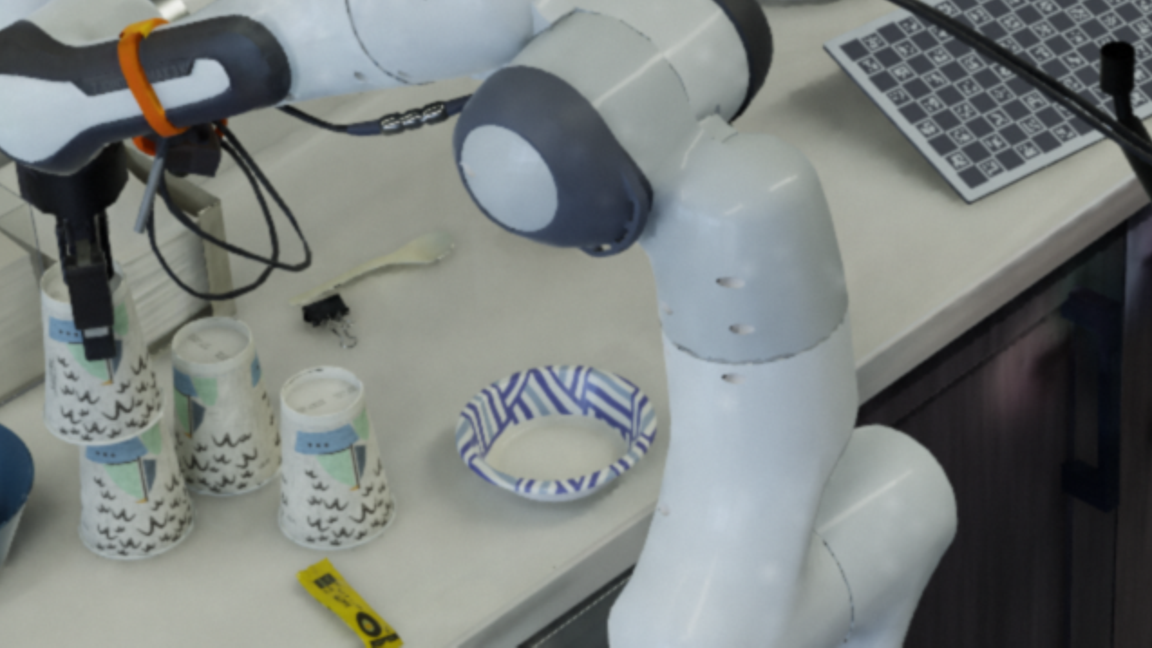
**Camera-to-purple patterned paper dish at (516, 442) range (m)? Round it.**
2.7 meters.

**How far is the paper cup at (143, 505) to the purple patterned paper dish at (516, 442) (m)? Round it.**
0.3 meters.

**how far away is the paper cup at (143, 505) from the camera in this shot
In m, please. Round it.**
2.6 meters.

